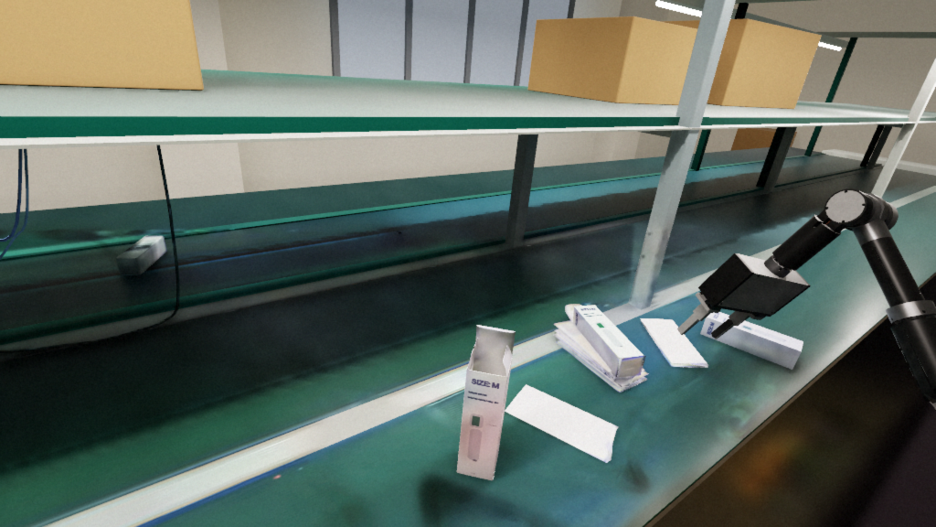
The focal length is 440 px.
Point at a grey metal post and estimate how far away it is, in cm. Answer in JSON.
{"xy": [664, 219], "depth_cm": 96.3}
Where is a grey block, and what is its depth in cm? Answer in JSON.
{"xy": [154, 252], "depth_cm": 105.2}
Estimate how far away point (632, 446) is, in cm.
66.4
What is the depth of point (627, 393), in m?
0.774
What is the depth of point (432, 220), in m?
1.496
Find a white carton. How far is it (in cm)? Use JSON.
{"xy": [610, 353], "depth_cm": 79.0}
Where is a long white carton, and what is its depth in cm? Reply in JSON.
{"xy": [762, 346], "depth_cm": 90.1}
